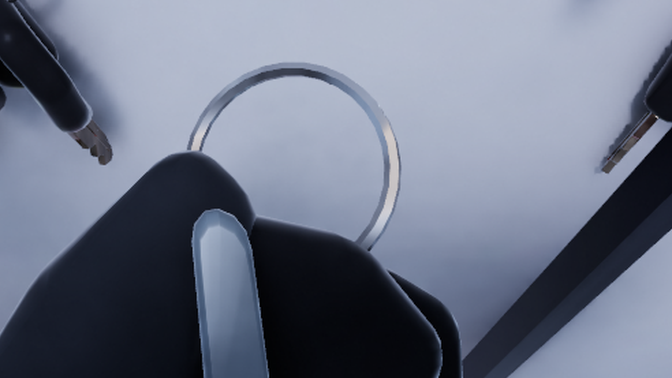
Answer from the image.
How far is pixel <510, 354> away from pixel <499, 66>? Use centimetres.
18.9 cm.

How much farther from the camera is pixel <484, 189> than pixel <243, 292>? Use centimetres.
18.4 cm.

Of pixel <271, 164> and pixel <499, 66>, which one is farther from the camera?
Pixel <271, 164>.

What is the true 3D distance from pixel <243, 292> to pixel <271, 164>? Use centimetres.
16.0 cm.

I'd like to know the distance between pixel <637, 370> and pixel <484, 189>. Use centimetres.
24.3 cm.

